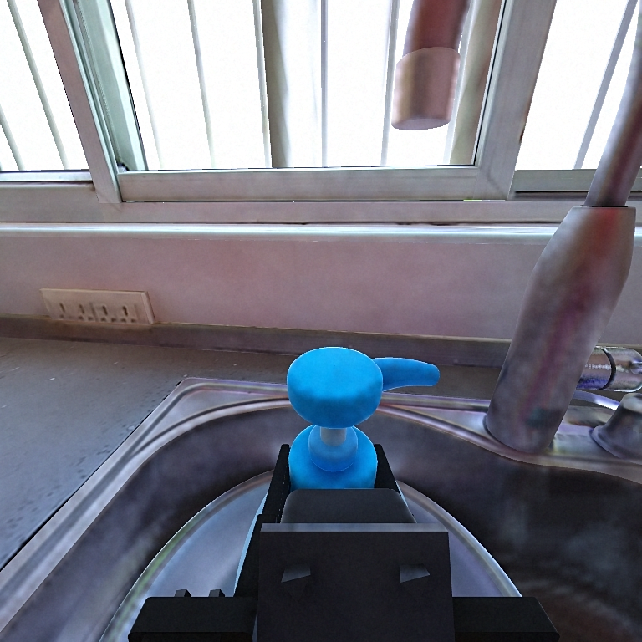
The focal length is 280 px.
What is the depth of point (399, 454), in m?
0.325
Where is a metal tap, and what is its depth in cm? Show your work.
Location: (560, 347)
Edges: (530, 452), (607, 205)
Size in the image = √((607 − 530)² + (452 − 205)²) = 259 px
Real size ≈ 21.5 cm
Distance from the camera = focal length × real size ÷ size in the image = 280 × 21.5 ÷ 259 = 23.2 cm
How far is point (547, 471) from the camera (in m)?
0.254
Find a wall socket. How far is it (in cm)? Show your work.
Location: (64, 306)
Edges: (44, 303), (152, 308)
Size in the image = √((152 − 44)² + (308 − 303)²) = 108 px
Real size ≈ 18.6 cm
Distance from the camera = focal length × real size ÷ size in the image = 280 × 18.6 ÷ 108 = 48.2 cm
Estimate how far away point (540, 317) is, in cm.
22.4
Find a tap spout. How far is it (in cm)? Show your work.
Location: (438, 35)
Edges: (400, 59), (458, 69)
Size in the image = √((458 − 400)² + (69 − 59)²) = 59 px
Real size ≈ 2.3 cm
Distance from the camera = focal length × real size ÷ size in the image = 280 × 2.3 ÷ 59 = 10.9 cm
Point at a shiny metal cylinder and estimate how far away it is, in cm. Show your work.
Location: (619, 357)
Edges: (618, 347), (618, 391)
Size in the image = 391 − 347 = 44 px
Real size ≈ 3.7 cm
Distance from the camera = focal length × real size ÷ size in the image = 280 × 3.7 ÷ 44 = 23.5 cm
